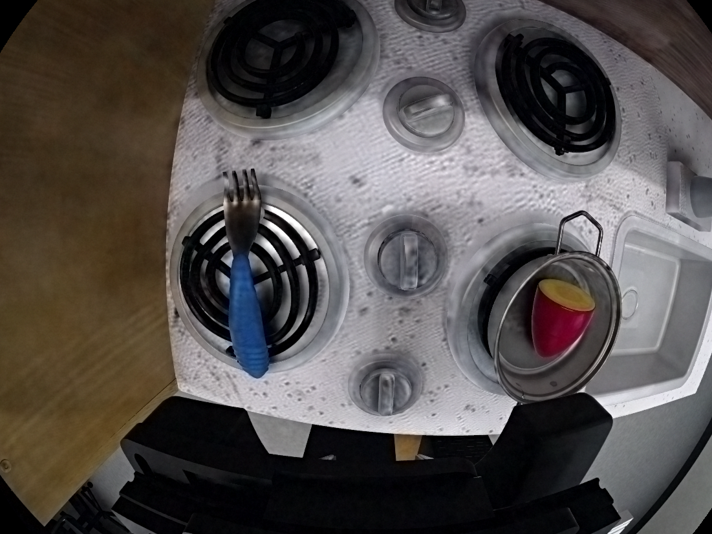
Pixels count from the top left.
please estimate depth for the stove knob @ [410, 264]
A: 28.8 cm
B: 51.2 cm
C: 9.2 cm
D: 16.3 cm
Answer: D
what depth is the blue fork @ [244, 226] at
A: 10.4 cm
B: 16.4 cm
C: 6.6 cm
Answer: B
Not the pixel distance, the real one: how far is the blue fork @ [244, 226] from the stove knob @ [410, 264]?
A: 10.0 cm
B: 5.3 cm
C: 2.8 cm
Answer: A
